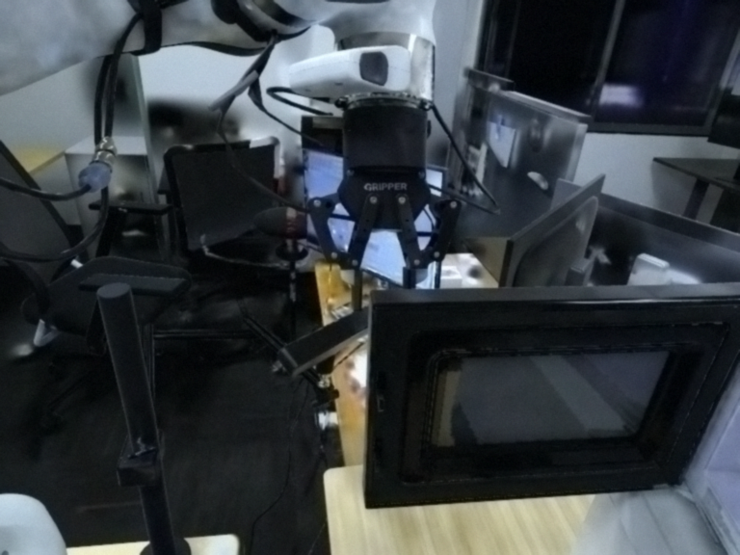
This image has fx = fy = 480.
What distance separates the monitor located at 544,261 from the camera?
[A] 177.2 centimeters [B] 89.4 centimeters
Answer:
B
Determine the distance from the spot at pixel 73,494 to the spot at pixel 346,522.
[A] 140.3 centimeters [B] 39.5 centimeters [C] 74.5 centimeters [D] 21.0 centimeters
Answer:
A
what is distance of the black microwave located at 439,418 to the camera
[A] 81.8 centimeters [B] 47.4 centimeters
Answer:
B
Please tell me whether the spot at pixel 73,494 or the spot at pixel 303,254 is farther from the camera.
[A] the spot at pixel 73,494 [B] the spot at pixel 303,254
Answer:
B
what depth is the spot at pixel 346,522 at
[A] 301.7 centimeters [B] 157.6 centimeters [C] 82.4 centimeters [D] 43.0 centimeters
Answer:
C
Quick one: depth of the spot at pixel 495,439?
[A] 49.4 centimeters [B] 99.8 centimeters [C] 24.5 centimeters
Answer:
A
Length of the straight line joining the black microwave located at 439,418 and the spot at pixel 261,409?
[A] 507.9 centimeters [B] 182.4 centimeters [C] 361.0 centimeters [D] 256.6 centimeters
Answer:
B
